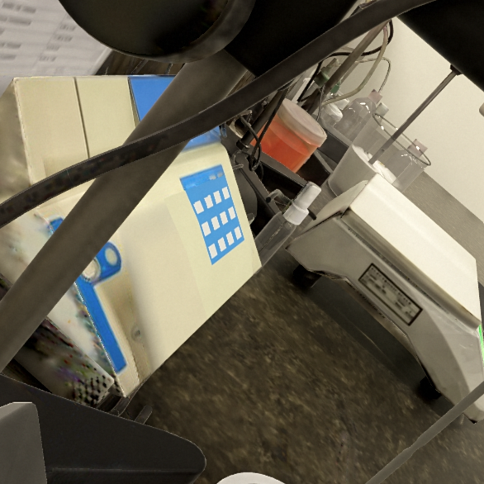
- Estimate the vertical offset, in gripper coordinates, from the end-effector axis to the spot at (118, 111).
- Down 2.6 cm.
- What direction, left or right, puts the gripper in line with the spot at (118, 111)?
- Left.
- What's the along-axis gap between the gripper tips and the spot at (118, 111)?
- 39.2 cm.
